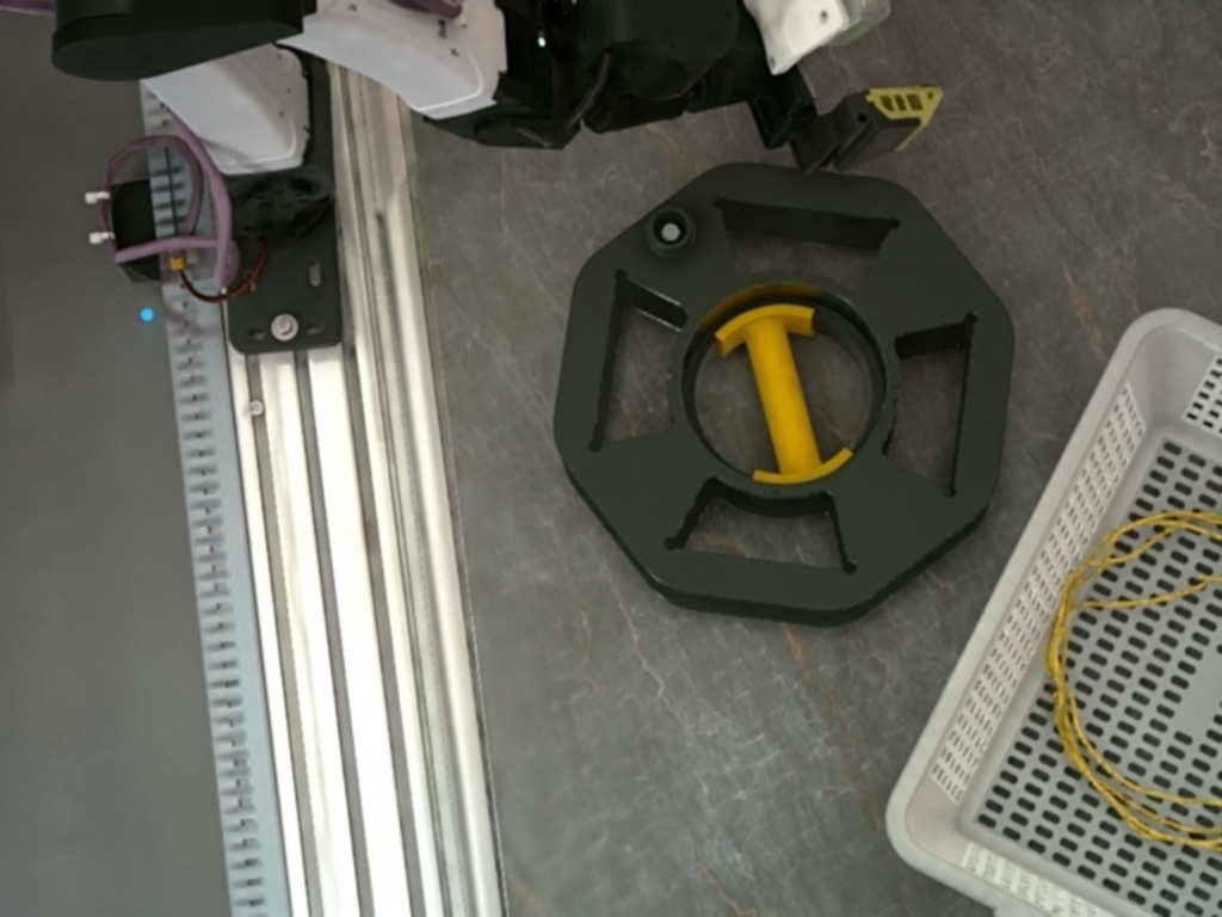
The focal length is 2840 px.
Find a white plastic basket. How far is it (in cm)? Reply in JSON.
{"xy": [1158, 369], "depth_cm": 164.0}
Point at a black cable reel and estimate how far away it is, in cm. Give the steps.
Position in the image: (653, 491)
Endpoints: (561, 366), (1005, 422)
Apparent size = sqrt((1005 - 561)**2 + (422 - 366)**2) = 448 px
Physical size ~ 25.8 cm
Depth = focal length * physical size / apparent size = 2840 * 25.8 / 448 = 163.6 cm
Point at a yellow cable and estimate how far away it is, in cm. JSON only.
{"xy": [1071, 744], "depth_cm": 164.6}
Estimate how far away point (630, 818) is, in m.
1.666
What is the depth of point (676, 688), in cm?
168.0
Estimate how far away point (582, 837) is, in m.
1.665
